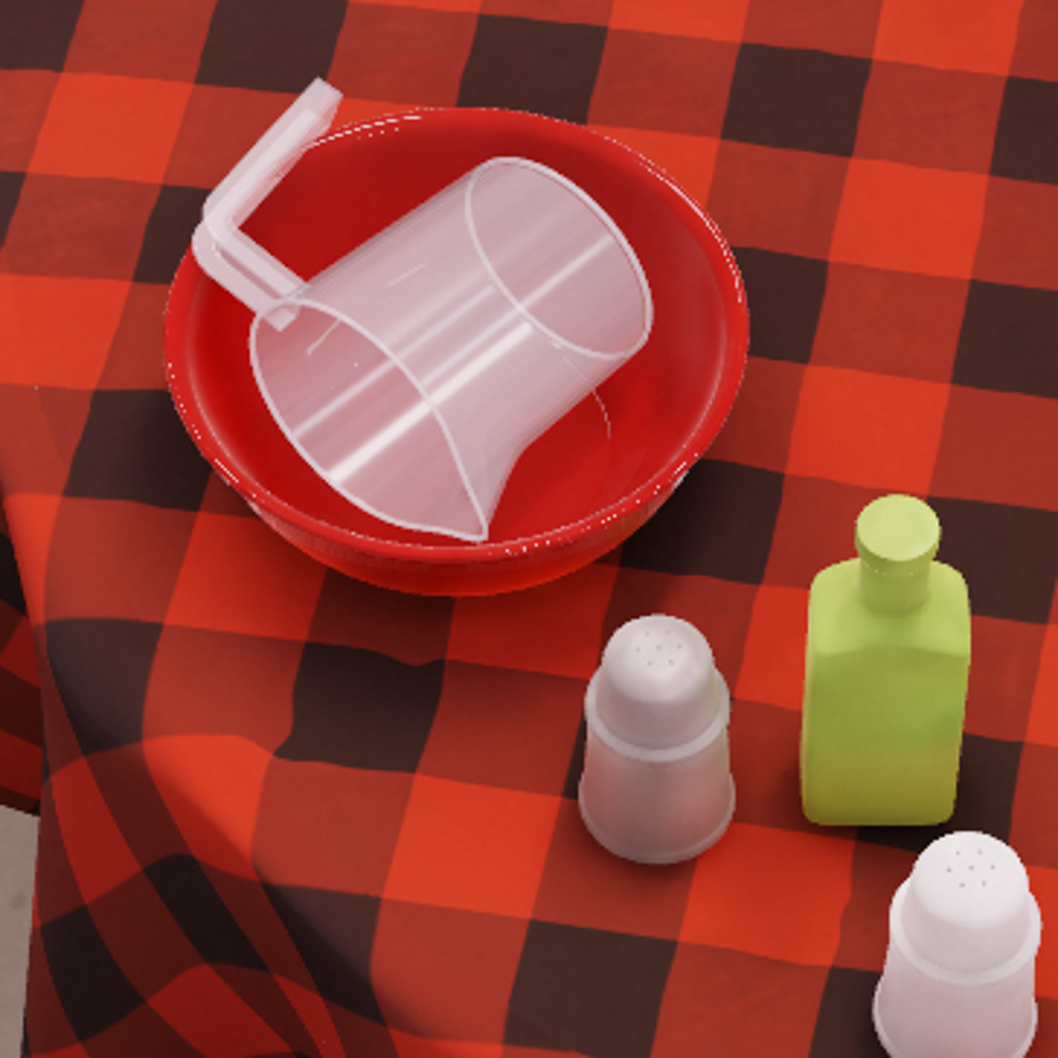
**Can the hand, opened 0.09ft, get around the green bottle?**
No.

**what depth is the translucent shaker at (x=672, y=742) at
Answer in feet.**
4.3

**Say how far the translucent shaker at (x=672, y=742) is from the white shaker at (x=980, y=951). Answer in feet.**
0.3

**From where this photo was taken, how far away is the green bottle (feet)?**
4.2

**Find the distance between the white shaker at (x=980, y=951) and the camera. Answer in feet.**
4.1

